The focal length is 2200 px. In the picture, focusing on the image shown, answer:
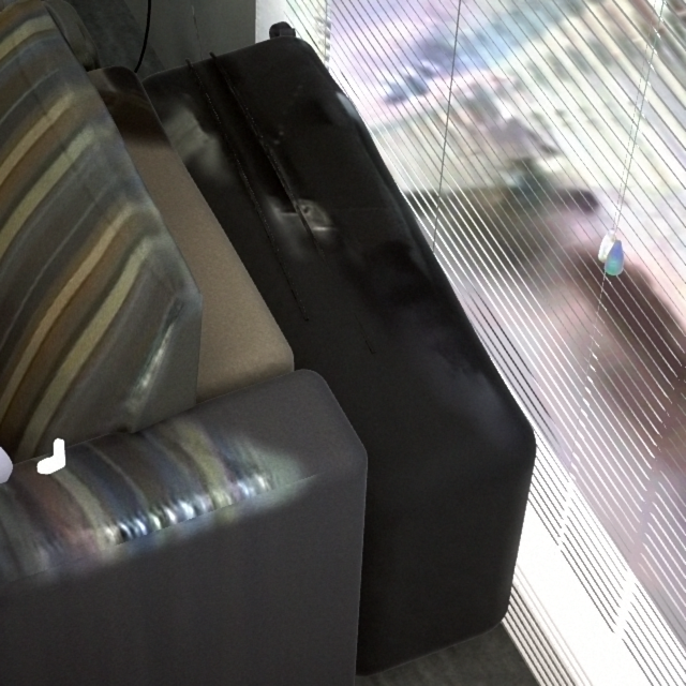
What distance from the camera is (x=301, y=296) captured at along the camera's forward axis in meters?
2.799

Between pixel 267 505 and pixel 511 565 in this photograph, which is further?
pixel 511 565

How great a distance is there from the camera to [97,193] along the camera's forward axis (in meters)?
2.531

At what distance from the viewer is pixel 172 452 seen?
243.9cm

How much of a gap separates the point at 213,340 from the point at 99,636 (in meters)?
0.374

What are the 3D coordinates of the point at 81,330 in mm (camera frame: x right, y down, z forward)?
(-295, -14, 2490)

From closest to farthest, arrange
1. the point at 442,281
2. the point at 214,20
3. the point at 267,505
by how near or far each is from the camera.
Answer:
the point at 267,505
the point at 442,281
the point at 214,20

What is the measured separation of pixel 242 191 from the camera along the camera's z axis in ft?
9.575

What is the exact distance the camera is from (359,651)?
9.459 ft

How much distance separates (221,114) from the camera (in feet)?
9.865

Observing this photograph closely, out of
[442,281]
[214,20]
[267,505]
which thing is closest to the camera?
[267,505]

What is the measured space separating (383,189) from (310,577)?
1.938ft

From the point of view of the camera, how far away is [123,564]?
93.82 inches

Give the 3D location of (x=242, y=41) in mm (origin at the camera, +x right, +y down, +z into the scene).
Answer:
(-151, -454, 3308)

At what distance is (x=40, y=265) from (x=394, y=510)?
1.700 feet

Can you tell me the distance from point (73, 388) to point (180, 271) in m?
0.196

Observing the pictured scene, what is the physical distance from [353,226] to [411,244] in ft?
0.270

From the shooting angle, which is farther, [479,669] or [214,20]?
[214,20]

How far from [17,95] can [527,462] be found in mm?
766

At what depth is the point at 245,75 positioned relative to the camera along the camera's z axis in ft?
9.994

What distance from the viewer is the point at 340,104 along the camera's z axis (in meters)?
3.008

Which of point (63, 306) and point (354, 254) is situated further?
point (354, 254)

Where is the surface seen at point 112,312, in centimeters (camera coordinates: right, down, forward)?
(-25.8, -3.4, 246.0)
